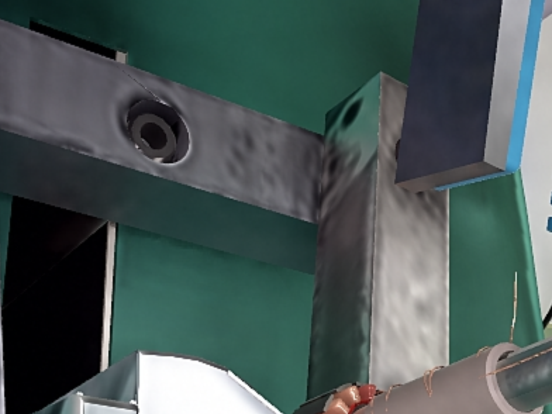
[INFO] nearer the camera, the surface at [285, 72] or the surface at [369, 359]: the surface at [369, 359]
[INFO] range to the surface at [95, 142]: 24.0 centimetres
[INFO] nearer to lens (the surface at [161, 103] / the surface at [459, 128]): the surface at [459, 128]
